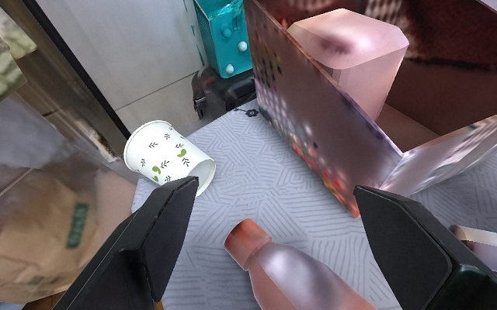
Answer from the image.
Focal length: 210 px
Sideways distance, fingertips to the white leaf print paper cup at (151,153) (mm)? 123 millimetres left
Sideways, where's the spot at (455,1) compared to the fingertips (mm)? 179 millimetres right
How should I move — left/right, up/down — so the gripper aims at the spot at (360,232) (mm)? 89 millimetres right, then 98 millimetres down
Under 50 millimetres from my fingertips to the spot at (307,228)? Write 1 for yes and 0 for no. 0
